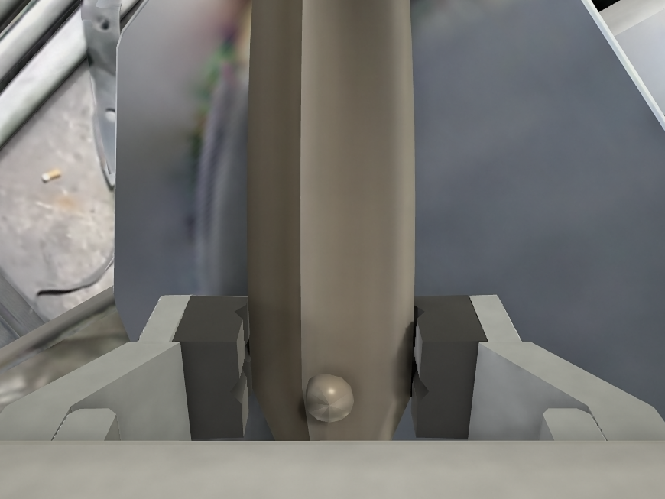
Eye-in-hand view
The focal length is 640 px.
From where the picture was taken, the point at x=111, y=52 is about 0.93 m away.
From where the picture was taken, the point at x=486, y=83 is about 0.13 m away.
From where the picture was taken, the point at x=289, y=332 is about 0.11 m away.
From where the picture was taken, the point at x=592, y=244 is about 0.14 m away.
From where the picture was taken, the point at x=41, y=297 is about 1.10 m away.
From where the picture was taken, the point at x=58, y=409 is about 0.08 m away.
